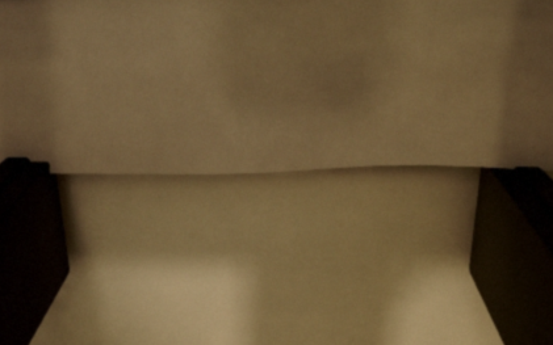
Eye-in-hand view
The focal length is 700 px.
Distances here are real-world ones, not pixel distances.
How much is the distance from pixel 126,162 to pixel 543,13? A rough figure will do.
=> 7 cm
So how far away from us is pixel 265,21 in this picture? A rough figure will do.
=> 11 cm
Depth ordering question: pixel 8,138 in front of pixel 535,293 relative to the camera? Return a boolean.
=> False
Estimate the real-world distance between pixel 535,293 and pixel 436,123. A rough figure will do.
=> 3 cm
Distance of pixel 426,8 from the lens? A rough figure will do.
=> 11 cm
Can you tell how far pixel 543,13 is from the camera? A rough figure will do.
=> 11 cm
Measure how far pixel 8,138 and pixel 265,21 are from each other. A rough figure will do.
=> 5 cm
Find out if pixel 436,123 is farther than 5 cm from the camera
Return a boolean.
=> True
